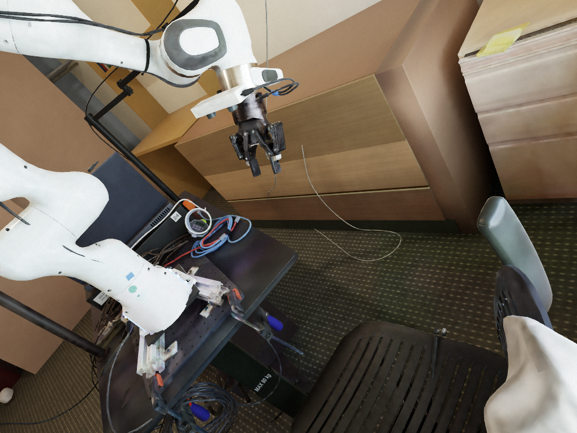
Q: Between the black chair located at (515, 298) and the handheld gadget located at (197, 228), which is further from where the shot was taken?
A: The handheld gadget.
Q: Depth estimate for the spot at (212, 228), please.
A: 1.179 metres.
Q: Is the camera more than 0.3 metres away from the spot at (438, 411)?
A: Yes.
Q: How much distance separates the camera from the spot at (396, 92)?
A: 1.085 metres.
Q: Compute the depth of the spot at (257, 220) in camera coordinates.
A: 2.366 metres.
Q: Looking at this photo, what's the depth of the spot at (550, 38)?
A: 0.900 metres.
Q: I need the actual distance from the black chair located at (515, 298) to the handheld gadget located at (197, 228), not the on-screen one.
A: 0.988 metres.
